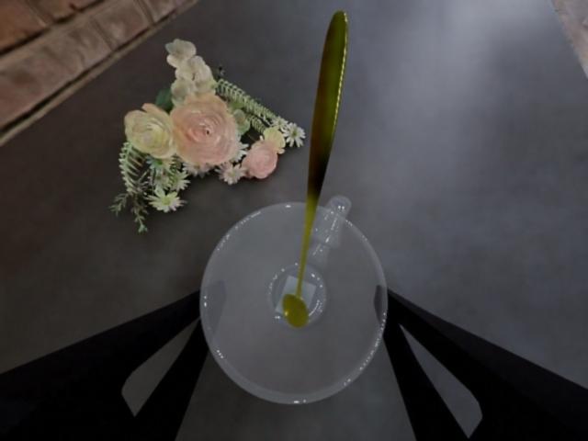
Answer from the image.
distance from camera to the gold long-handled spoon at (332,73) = 6 cm
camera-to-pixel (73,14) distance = 31 cm
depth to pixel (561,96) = 27 cm
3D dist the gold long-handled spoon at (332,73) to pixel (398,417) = 21 cm
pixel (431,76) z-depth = 30 cm
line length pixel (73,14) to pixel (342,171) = 53 cm
